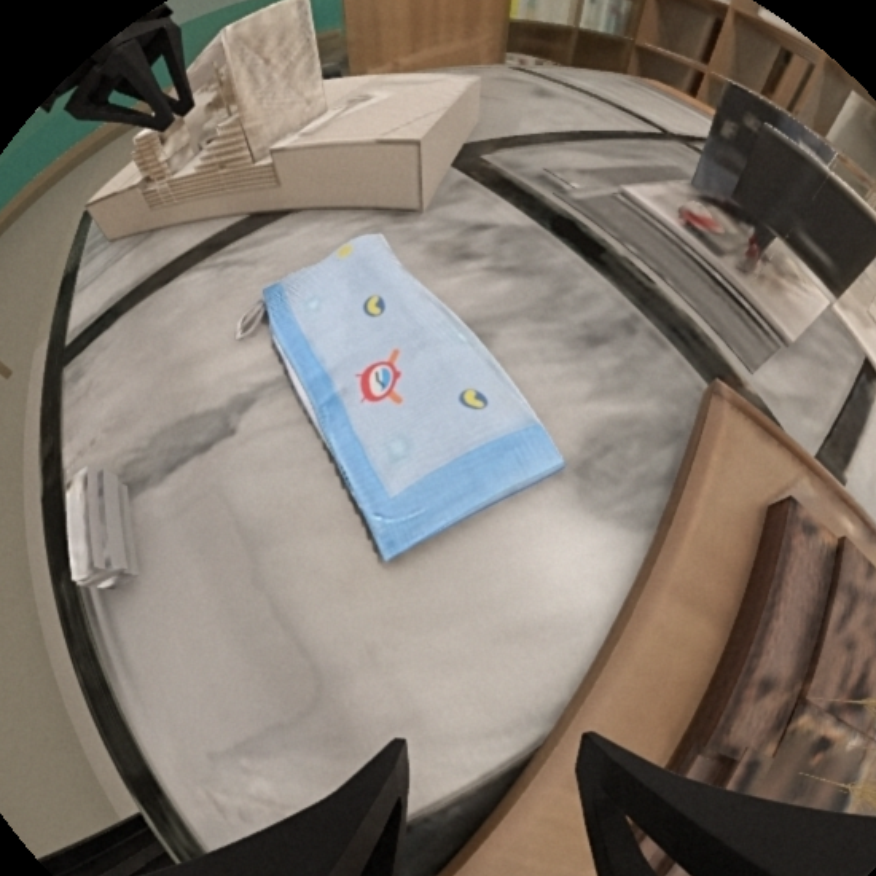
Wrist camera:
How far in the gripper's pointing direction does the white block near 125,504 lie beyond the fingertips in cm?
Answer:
15.3 cm.
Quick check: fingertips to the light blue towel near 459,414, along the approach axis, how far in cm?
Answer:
16.4 cm.
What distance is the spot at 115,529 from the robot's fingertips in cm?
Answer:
28.5 cm.
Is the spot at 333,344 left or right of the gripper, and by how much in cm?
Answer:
10.1 cm left.
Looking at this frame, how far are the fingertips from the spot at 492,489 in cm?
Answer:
15.7 cm.
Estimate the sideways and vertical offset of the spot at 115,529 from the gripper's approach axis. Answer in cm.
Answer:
25.6 cm left; 2.5 cm up.
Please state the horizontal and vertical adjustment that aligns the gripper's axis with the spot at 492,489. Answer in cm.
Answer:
1.0 cm right; 5.3 cm up.
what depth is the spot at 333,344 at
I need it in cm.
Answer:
26.4 cm.
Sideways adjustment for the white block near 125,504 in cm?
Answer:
27.4 cm left.
